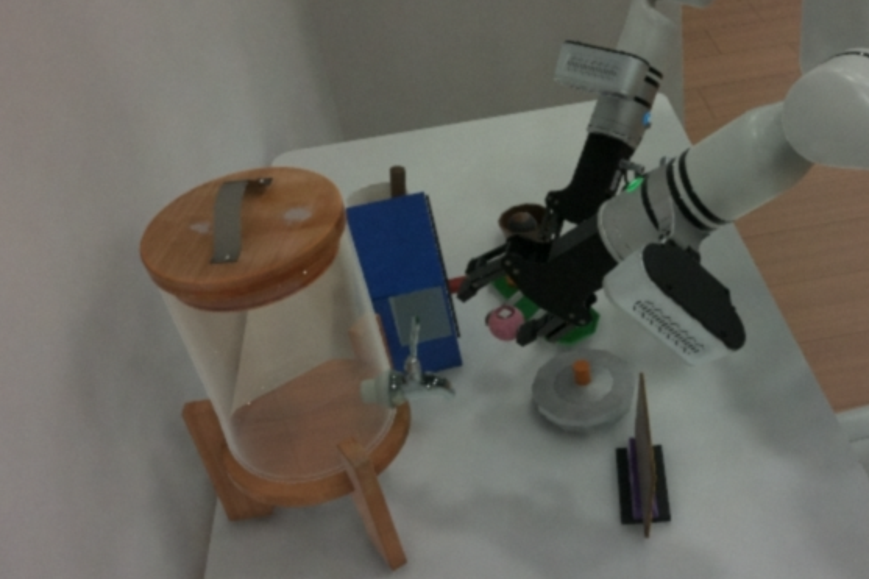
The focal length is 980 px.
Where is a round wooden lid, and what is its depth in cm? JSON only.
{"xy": [278, 231], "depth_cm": 71.7}
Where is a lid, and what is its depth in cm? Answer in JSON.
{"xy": [584, 386], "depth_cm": 97.2}
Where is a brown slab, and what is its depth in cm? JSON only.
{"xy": [643, 461], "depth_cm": 85.7}
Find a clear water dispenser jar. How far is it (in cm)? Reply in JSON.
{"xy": [283, 400], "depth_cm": 74.6}
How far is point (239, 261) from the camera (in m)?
0.692
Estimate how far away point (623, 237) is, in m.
0.675
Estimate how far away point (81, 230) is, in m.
0.762
